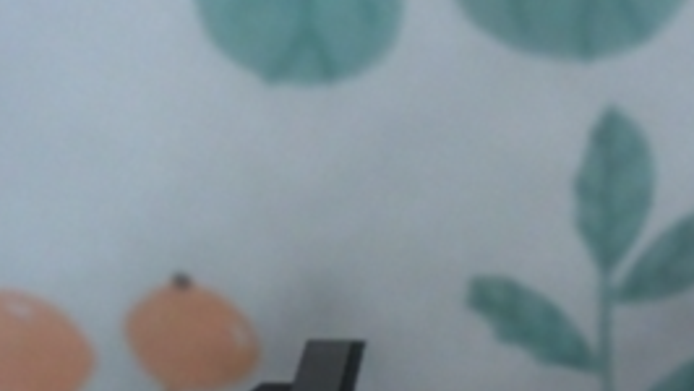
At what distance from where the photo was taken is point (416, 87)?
19.2 cm

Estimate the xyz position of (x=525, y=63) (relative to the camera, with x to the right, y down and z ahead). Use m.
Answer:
(0.025, -0.019, 0.188)

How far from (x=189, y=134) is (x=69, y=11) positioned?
0.076 ft

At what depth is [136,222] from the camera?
204 millimetres

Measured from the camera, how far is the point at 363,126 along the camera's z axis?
0.195 metres

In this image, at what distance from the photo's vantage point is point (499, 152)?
19.4 cm

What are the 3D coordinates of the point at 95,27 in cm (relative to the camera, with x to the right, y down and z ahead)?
(-3.5, -2.3, 19.3)

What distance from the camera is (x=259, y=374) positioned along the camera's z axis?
0.211 m

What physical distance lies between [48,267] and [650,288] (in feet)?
0.304

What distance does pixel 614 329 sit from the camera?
20.4cm

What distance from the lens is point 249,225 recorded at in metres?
0.202

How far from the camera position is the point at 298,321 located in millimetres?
207

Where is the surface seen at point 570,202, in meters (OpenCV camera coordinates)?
(0.033, 0.001, 0.196)

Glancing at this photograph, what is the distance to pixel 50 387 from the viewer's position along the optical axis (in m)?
0.217
